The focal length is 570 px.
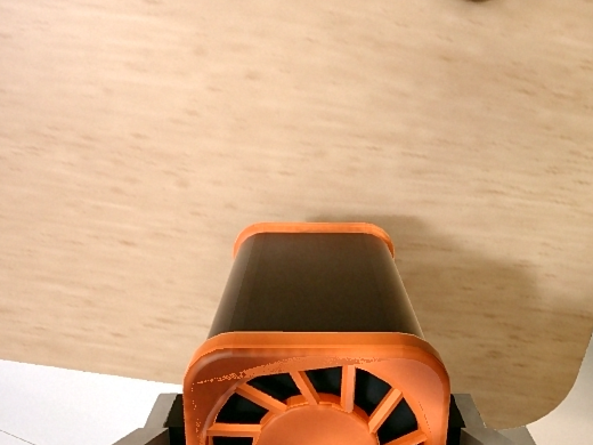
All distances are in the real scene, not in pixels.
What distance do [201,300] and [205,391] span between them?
14.2 cm

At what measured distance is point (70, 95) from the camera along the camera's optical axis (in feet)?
0.775

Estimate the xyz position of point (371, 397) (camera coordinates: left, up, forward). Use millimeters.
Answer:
(-17, -40, 131)

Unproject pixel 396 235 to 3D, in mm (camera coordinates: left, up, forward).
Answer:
(-44, -6, 250)

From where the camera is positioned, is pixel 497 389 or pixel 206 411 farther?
pixel 497 389

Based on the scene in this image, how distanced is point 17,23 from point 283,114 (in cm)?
11.0

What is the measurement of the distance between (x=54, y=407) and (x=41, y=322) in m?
1.030

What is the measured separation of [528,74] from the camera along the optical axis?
229 millimetres

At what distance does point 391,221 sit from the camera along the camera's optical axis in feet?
0.816

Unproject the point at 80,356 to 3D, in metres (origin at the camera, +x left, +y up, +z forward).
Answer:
(0.101, -0.063, 0.271)

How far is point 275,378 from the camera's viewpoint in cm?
13.0

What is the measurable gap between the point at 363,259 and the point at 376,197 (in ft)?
0.251

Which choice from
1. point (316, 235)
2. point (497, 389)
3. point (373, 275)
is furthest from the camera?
point (497, 389)

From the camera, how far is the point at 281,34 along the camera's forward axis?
0.227 meters

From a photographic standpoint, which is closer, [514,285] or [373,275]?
[373,275]

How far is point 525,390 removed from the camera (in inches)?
10.69

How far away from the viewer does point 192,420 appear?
0.124m

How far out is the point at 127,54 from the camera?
23.1cm

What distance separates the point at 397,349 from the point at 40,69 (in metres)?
0.191

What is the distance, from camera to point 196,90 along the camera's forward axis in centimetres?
23.4

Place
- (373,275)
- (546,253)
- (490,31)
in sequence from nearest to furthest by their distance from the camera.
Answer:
1. (373,275)
2. (490,31)
3. (546,253)

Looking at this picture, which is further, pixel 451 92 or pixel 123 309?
pixel 123 309
